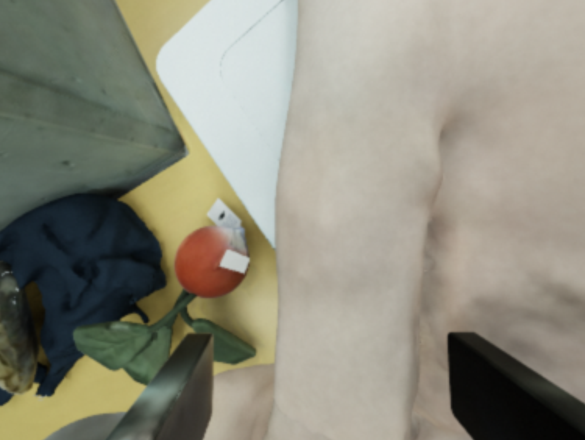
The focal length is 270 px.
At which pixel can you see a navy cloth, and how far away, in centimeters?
(52, 244), 29.2 centimeters

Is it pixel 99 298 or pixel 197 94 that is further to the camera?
pixel 99 298

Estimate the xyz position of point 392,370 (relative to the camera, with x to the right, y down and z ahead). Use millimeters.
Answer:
(25, 38, 77)

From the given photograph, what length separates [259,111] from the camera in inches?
6.10

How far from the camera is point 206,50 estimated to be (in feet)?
0.51

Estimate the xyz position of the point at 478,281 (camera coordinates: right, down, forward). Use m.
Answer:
(0.051, 0.016, 0.082)

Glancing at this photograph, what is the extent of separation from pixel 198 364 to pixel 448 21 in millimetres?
99

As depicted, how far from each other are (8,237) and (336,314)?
0.40 meters

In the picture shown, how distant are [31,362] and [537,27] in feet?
1.72

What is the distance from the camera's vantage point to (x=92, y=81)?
0.22 metres

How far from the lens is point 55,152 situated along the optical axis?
0.22m

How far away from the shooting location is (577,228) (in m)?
0.07

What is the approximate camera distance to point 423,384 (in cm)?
10.4

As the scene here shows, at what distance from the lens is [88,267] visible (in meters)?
0.30

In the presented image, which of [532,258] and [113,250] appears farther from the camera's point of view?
[113,250]

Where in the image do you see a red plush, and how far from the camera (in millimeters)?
[205,256], 265 millimeters

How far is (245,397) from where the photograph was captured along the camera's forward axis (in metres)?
0.15

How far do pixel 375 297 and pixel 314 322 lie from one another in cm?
1.8
